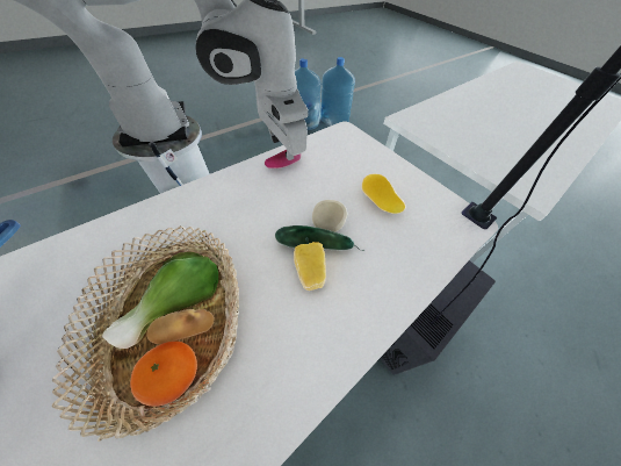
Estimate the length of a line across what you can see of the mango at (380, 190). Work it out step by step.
Physical span: about 13.0 cm
Edges: (365, 176), (401, 211)
Span in the image = sqrt((401 - 365)^2 + (211 - 176)^2) = 50 px
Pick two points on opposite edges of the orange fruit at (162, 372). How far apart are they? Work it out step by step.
Physical span: about 7.6 cm
Edges: (144, 354), (183, 393)
Span in the image = sqrt((183 - 144)^2 + (393 - 354)^2) = 55 px
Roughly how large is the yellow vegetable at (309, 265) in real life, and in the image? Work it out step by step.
Physical span: about 10.3 cm
Edges: (307, 237), (312, 289)
Span in the image = sqrt((312 - 307)^2 + (289 - 237)^2) = 52 px
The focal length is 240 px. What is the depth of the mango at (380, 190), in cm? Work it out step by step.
Depth = focal length * physical span / span in the image = 240 * 13.0 / 50 = 62.4 cm
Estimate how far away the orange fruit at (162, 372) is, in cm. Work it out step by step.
Depth = focal length * physical span / span in the image = 240 * 7.6 / 55 = 33.2 cm
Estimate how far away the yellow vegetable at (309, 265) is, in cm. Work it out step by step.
Depth = focal length * physical span / span in the image = 240 * 10.3 / 52 = 47.5 cm
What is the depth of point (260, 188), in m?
0.626
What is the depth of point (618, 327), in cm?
128.6
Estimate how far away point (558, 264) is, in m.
1.499
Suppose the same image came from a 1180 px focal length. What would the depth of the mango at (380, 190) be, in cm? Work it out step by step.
Depth = focal length * physical span / span in the image = 1180 * 13.0 / 50 = 306.8 cm
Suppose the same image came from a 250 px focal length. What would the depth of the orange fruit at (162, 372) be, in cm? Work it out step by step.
Depth = focal length * physical span / span in the image = 250 * 7.6 / 55 = 34.5 cm
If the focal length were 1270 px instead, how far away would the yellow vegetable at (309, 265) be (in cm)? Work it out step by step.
Depth = focal length * physical span / span in the image = 1270 * 10.3 / 52 = 251.6 cm
